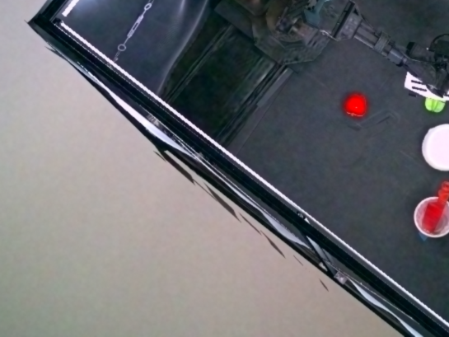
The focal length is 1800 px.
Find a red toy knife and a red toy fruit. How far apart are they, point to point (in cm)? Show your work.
Red toy knife: at (432, 222), depth ~ 445.9 cm
Red toy fruit: at (358, 103), depth ~ 451.3 cm
Difference across the image ~ 34.2 cm
Depth difference = 451.3 - 445.9 = 5.4 cm
Straight-line distance = sqrt(difference across the image**2 + depth difference**2) = sqrt(34.2**2 + 5.4**2) = 34.6 cm
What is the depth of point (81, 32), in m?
3.65
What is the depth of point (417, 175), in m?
4.52
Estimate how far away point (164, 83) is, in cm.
459.8
